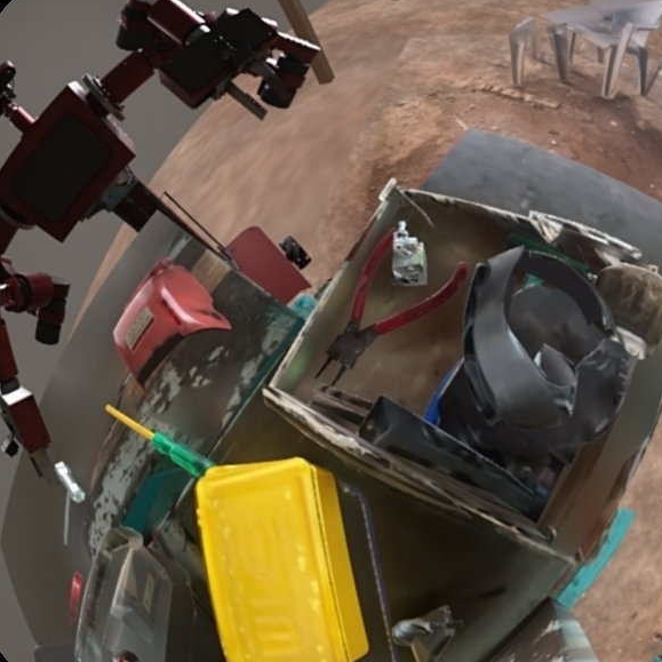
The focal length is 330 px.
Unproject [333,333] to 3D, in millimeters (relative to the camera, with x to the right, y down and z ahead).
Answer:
(2, 2, 326)

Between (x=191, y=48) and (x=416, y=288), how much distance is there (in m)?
0.43

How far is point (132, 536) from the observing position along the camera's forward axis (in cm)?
25.2

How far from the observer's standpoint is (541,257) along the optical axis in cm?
21.2

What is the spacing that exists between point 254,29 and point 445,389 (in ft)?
1.68

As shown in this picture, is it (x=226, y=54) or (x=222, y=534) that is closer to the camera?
(x=222, y=534)

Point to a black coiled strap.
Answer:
[519, 381]

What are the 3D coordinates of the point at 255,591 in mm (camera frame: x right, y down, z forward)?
(-64, 200, 200)

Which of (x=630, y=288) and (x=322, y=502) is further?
(x=322, y=502)

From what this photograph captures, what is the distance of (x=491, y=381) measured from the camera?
7.96 inches

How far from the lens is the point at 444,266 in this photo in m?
0.31

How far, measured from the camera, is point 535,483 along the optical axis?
193 millimetres

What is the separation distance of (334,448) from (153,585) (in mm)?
305

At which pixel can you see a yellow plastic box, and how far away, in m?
(268, 600), 0.195 m

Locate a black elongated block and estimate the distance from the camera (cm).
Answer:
[427,448], 20.9 cm

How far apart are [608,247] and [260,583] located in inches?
15.85

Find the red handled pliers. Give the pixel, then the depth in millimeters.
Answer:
(352, 340), 304 millimeters

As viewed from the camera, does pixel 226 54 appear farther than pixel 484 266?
Yes

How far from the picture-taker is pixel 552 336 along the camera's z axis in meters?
0.21

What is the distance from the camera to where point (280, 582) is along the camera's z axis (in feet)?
0.66

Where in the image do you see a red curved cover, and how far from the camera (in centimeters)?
(158, 318), 32.1 centimeters

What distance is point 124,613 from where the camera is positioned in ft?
0.90
